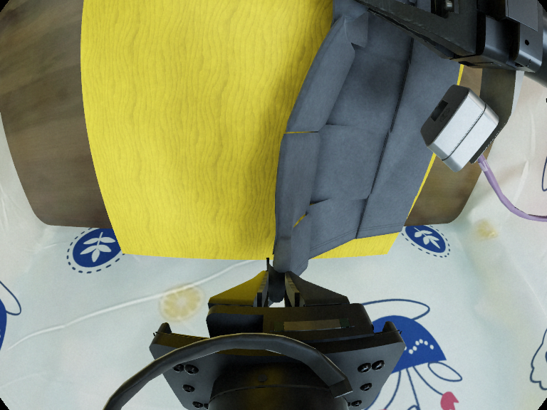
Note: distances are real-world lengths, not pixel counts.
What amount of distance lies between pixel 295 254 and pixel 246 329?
0.420 ft

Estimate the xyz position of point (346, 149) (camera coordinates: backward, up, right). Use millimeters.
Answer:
(-204, 52, 68)

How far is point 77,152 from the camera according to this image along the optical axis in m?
0.26

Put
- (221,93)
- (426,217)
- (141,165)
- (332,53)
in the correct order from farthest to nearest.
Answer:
(426,217) → (141,165) → (221,93) → (332,53)

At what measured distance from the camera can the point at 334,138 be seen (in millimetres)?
195

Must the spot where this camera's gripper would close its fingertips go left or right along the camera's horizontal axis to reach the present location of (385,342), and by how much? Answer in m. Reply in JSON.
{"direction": "right", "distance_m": 0.040}

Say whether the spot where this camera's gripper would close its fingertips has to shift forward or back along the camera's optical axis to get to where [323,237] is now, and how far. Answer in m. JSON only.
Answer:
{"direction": "forward", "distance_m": 0.076}

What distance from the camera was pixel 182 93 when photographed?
0.17 meters

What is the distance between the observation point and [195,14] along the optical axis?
0.13 meters

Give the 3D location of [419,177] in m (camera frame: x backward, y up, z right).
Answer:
(-0.237, 0.033, 0.175)

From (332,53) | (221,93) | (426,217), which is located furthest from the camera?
(426,217)

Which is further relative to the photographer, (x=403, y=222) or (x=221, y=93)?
(x=403, y=222)

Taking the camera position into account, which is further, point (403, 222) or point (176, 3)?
point (403, 222)

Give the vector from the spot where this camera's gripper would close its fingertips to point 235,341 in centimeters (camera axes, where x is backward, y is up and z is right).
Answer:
(12.1, 2.1, -1.2)

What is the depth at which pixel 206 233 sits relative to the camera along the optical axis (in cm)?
25.5

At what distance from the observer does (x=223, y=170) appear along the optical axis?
213mm

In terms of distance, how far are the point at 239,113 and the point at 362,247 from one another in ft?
0.79

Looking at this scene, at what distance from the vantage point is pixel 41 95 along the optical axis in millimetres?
192

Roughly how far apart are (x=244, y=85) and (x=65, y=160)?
0.33 metres

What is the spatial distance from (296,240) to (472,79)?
429mm

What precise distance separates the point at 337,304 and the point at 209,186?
170 millimetres

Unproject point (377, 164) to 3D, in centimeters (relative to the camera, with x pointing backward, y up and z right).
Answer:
(-22.3, 4.2, 10.9)

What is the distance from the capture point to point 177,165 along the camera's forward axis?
0.20 m

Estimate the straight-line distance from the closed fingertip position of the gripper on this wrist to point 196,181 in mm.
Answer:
119

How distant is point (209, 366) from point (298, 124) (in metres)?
0.14

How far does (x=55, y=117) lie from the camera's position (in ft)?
0.72

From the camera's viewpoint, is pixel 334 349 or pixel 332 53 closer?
pixel 334 349
